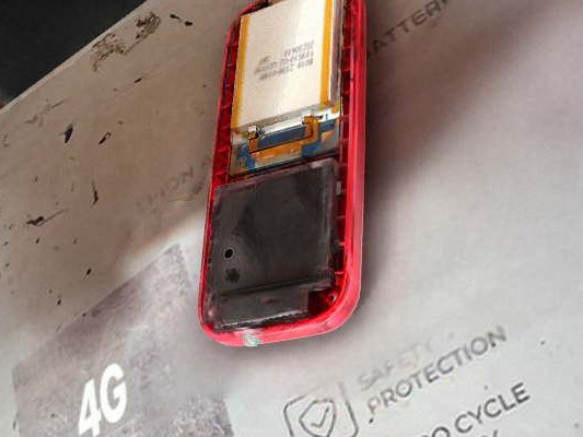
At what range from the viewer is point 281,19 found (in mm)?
276

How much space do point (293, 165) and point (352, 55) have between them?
1.39 inches

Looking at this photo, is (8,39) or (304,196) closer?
(304,196)

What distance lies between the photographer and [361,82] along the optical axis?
255 millimetres

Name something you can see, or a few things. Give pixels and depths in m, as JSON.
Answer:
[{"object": "black rectangular slab", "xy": [256, 239], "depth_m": 0.243}]

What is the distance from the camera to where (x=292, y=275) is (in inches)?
9.10

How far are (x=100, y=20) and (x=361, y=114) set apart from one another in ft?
1.15

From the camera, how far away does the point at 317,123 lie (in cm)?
25.5

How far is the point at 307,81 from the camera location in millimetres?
259

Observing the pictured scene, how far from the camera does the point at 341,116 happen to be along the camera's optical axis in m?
0.25

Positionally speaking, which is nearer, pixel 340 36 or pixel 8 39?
pixel 340 36

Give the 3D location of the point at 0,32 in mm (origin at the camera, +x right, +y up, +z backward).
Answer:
(-174, 112, -547)

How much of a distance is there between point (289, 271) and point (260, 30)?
3.36 inches

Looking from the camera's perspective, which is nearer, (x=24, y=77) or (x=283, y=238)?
(x=283, y=238)

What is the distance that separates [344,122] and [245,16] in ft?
0.19

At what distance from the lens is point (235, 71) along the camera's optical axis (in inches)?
11.21

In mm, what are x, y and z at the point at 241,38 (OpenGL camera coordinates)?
(-16, 56, -282)

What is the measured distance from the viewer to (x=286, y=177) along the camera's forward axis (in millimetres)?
247
